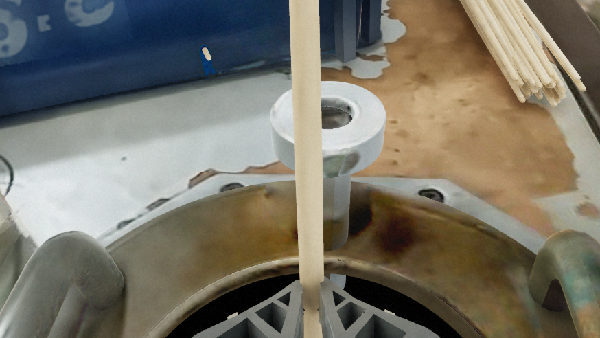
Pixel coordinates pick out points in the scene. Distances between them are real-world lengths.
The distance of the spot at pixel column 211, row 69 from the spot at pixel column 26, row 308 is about 241 mm.
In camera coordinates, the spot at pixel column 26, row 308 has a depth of 145 mm.
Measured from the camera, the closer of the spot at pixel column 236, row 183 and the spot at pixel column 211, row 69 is the spot at pixel column 236, row 183.
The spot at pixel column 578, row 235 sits 160 mm from the camera.
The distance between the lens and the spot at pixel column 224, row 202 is 227 mm.
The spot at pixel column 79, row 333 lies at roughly 183 mm from the camera.
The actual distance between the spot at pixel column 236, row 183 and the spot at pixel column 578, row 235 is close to 175 mm.
